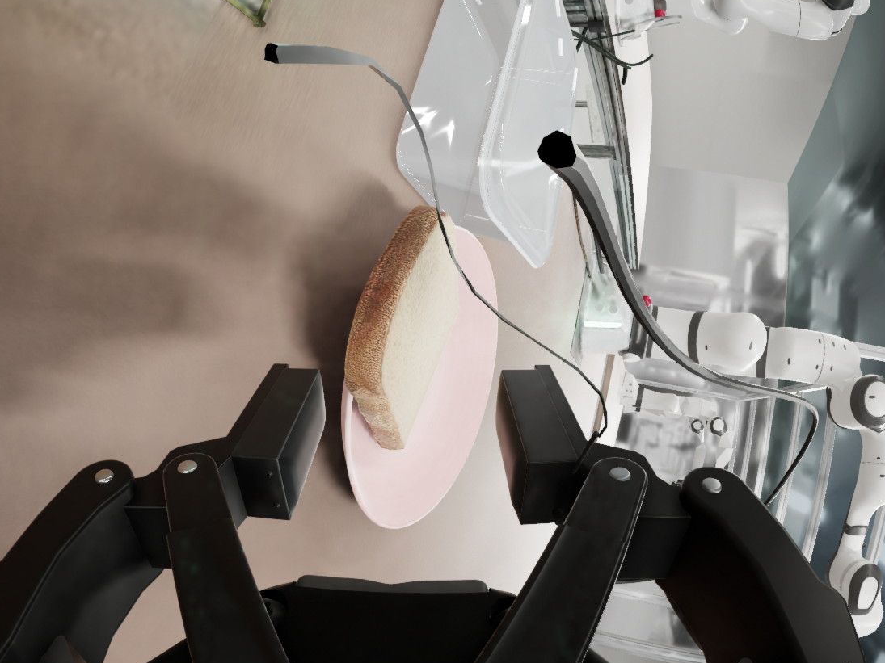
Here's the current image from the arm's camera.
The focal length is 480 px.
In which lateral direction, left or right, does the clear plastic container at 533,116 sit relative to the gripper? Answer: right
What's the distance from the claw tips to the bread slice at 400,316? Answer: about 6.0 cm
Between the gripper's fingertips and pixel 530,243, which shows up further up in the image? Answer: pixel 530,243
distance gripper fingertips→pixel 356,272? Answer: about 12.1 cm
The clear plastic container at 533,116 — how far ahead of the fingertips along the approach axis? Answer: about 17.4 cm
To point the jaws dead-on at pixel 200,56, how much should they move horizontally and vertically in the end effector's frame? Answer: 8.0 cm left and 11.4 cm up
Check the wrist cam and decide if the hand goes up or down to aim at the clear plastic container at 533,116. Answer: up
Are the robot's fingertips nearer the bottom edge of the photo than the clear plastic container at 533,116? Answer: yes
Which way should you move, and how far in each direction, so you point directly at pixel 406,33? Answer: 1.0 cm left and 14.9 cm up
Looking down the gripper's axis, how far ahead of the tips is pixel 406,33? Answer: about 16.6 cm
